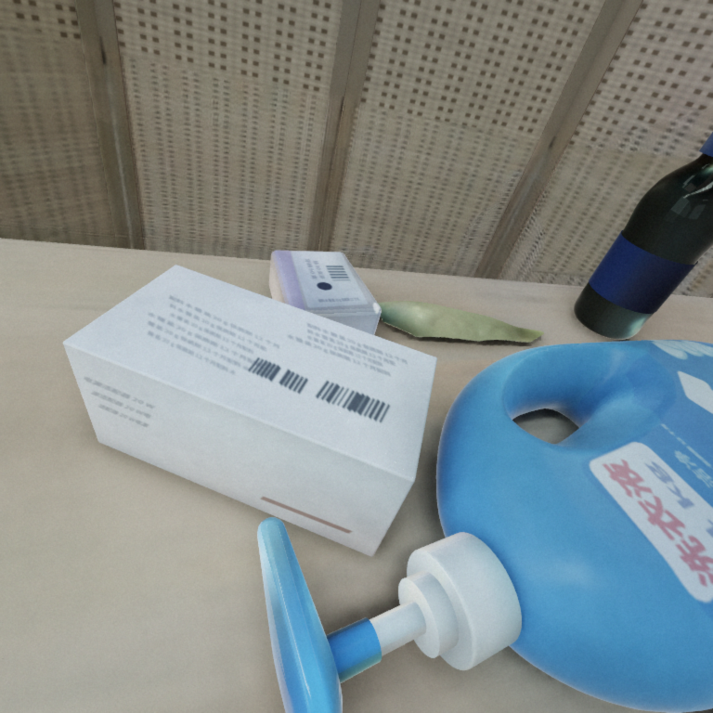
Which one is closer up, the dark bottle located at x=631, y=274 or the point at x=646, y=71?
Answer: The dark bottle located at x=631, y=274, I think.
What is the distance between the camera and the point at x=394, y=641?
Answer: It's roughly 10.9 cm from the lens.
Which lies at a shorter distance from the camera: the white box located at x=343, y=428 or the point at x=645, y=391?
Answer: The white box located at x=343, y=428 is nearer the lens.
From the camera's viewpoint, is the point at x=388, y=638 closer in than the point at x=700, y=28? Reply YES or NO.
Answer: YES
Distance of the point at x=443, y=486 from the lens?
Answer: The point at x=443, y=486 sits about 14.9 cm away.
